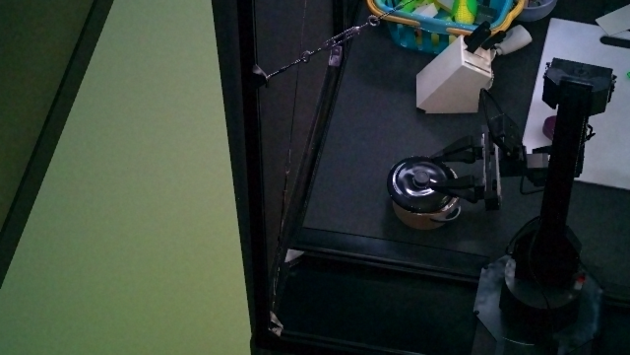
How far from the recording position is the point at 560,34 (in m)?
2.98

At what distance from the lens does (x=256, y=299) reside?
252.1 cm

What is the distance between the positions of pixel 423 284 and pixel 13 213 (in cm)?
126.8

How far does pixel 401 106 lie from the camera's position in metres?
2.90

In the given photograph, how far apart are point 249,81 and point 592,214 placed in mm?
872

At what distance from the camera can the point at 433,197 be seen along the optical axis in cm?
269.5

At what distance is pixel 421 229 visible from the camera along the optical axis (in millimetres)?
2728

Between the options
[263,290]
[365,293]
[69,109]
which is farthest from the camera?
[69,109]

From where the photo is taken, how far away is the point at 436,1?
2.99m

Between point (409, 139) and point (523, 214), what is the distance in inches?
9.84

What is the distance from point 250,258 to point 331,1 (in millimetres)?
589

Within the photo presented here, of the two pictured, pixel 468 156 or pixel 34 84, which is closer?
pixel 468 156

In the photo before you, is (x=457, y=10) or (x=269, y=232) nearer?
(x=269, y=232)

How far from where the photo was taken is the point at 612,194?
277.0 cm

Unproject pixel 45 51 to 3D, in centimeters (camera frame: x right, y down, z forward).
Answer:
(-61.4, -28.6, 368.5)

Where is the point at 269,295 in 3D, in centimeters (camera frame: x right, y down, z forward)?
(-7.2, 18.5, 253.6)

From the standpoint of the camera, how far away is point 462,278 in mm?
2656
